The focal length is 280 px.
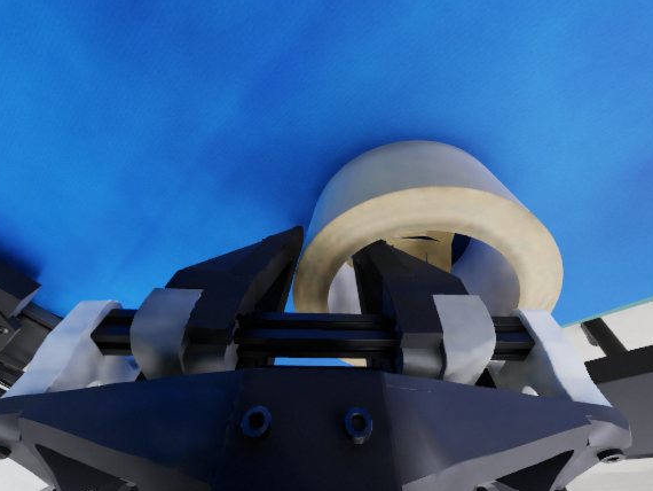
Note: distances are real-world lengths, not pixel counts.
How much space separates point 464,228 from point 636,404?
3.154 ft

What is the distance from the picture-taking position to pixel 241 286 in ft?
0.281

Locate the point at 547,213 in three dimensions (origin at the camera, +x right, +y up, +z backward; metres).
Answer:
(0.115, 0.017, -0.142)

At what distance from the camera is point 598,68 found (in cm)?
10.4

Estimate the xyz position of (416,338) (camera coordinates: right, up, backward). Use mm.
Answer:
(24, -24, -74)

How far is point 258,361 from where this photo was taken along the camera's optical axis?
0.106m

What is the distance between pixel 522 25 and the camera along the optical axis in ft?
0.328

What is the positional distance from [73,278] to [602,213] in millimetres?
350

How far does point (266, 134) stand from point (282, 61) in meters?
0.033

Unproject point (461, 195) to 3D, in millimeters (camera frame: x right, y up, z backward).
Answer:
(43, 16, -87)

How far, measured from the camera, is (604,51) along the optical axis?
10.1 centimetres

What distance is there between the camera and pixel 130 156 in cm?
15.6

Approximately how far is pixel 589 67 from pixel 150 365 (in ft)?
0.597

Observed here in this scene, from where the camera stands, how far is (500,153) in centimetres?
12.8

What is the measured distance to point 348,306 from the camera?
0.151 metres

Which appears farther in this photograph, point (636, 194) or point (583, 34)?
point (636, 194)

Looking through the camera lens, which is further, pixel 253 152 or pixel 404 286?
pixel 253 152

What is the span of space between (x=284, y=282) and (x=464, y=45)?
0.124 meters

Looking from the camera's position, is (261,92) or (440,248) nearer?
(261,92)

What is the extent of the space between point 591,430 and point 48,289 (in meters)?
0.329

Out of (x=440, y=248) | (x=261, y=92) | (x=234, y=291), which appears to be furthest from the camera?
(x=440, y=248)

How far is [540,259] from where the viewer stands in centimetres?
9.8

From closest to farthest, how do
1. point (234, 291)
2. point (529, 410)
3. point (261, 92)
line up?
point (529, 410) < point (234, 291) < point (261, 92)
